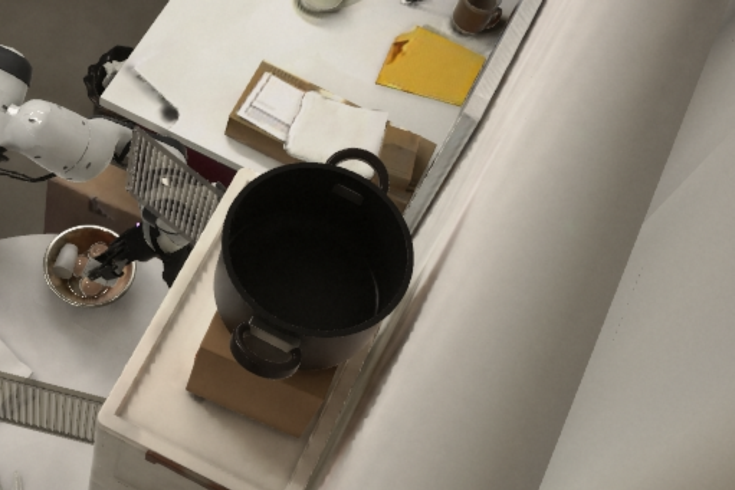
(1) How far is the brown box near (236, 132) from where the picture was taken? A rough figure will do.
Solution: The camera is 2.9 meters from the brown box near (236, 132).
